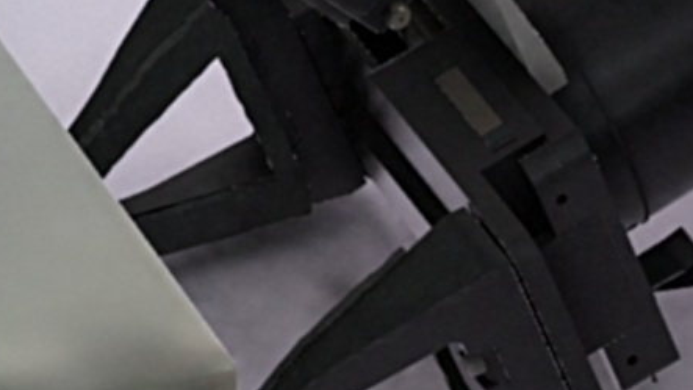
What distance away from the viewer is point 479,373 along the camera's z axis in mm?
1135

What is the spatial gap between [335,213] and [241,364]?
0.192 feet

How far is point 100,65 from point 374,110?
0.10 meters

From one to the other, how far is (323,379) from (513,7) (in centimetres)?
8.1

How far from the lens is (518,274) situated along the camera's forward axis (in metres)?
1.15

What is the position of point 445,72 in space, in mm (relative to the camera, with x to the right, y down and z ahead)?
(19, -24, 1160)

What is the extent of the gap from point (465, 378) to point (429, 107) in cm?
5.3

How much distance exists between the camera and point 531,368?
113.2 centimetres

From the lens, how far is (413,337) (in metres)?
1.13

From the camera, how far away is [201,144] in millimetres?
1278

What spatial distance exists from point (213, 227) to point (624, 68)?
0.11 m

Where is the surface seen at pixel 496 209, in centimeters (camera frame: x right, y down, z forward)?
(2.8, 0.3, 112.7)

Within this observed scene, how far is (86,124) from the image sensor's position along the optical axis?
1.21m

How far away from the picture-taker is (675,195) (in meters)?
1.19

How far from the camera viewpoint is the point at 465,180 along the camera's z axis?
3.726 ft

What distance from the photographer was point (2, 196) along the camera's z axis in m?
1.11

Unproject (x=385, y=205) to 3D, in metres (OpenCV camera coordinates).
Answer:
(0.008, 0.002, 1.262)

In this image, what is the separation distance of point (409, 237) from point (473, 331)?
129 mm
